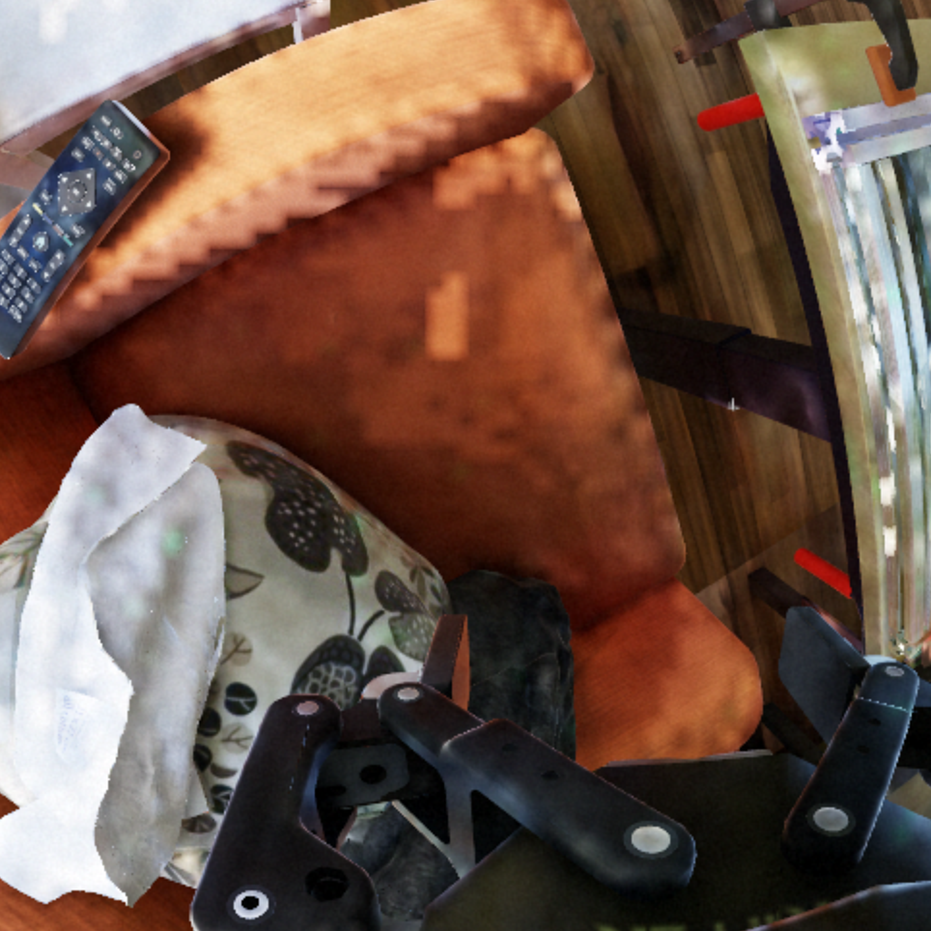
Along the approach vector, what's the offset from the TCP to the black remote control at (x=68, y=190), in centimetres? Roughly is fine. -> 14
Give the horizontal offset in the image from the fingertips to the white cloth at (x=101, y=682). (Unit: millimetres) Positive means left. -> +224
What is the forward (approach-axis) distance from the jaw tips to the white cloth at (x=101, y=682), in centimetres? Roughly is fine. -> 5
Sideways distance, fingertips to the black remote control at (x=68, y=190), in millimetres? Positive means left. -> +283
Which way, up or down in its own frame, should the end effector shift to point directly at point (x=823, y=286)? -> up
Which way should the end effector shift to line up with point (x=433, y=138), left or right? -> left
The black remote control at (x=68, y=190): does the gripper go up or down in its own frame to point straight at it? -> up
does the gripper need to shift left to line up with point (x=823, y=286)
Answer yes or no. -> No
